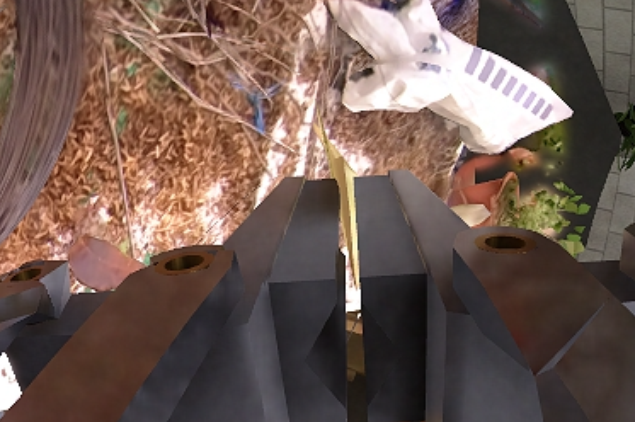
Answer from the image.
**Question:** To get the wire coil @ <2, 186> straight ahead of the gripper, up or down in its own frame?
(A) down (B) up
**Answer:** (A)

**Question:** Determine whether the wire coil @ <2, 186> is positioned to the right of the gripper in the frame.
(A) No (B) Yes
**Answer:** (A)

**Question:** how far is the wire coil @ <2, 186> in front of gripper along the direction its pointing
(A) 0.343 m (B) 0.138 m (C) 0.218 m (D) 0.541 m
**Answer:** (B)

